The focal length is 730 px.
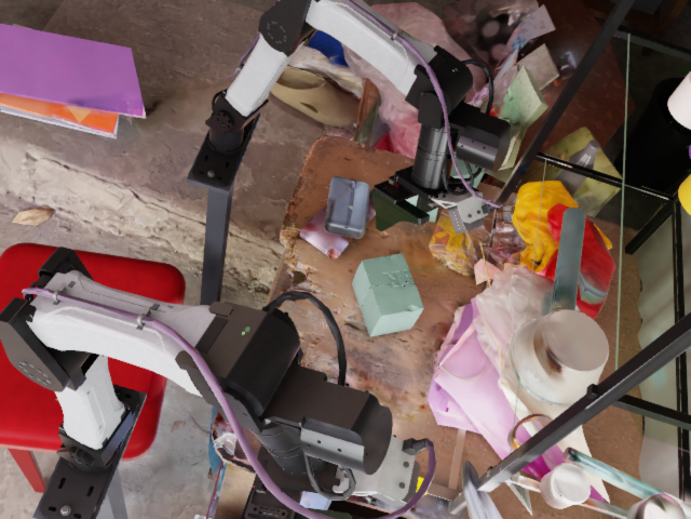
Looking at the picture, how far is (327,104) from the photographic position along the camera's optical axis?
2.254 meters

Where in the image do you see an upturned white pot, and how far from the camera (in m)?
(559, 349), 1.000 m

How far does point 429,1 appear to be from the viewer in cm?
272.8

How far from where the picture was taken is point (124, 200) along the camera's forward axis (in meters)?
2.043

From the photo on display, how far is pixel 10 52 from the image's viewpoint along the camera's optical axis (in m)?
1.961

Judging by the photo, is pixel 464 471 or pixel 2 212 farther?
pixel 2 212

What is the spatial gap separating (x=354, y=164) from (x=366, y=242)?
0.182m

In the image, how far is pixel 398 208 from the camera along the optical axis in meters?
1.084

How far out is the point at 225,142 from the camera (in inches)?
52.98

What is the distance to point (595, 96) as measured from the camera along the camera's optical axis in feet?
6.885

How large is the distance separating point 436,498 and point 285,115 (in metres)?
1.463

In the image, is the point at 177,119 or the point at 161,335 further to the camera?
the point at 177,119

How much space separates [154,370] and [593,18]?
87.92 inches

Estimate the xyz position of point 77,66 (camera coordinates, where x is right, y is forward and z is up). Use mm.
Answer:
(-725, 1977, 521)

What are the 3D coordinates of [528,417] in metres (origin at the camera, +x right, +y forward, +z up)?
(0.250, 1.000, -0.216)

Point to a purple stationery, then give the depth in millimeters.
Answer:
[111, 82], 1974 millimeters

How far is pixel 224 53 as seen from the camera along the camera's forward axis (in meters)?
2.368

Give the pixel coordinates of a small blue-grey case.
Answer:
(349,194)

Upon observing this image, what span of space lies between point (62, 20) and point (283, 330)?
207.5cm

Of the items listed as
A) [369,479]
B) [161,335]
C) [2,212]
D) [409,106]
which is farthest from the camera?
[2,212]
